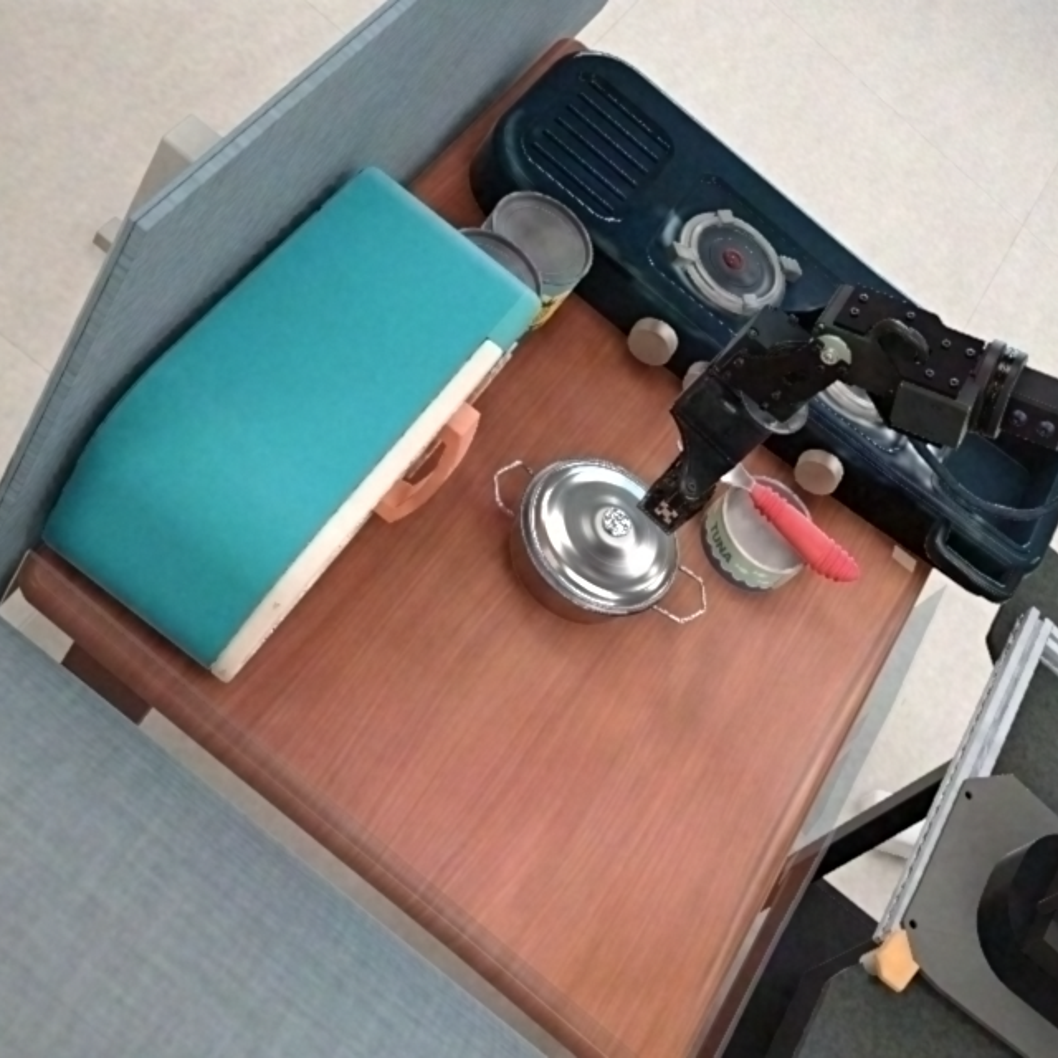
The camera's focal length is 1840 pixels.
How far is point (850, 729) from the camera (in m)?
1.107
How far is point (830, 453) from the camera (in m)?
1.156
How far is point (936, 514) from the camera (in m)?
1.168
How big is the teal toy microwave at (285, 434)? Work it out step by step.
Real span ≈ 24.1 cm
Opposite edges: (119, 601), (475, 245)
Span in pixels = √((475 - 119)² + (601 - 245)²) = 503 px
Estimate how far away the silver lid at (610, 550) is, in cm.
103.6
